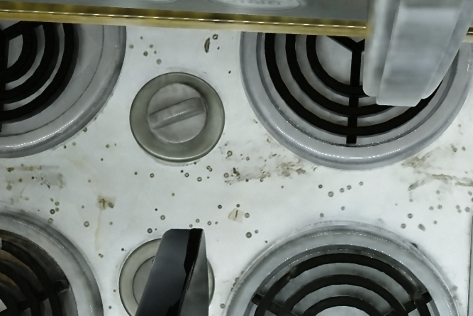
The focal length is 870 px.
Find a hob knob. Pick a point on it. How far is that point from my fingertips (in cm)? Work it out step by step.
Where the fingertips would meet: pixel (355, 278), depth ≈ 15.2 cm
Hob knob: pixel (173, 113), depth ≈ 48.0 cm
Forward = object depth - fingertip depth = 48.0 - 15.2 = 32.8 cm
Right of the fingertips ≈ -8.3 cm
Down from the fingertips ≈ -6.5 cm
Distance = √(forward² + right² + down²) = √(32.8² + (-8.3)² + (-6.5)²) = 34.5 cm
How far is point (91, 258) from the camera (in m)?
0.497
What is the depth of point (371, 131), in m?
0.481
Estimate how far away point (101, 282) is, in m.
0.495
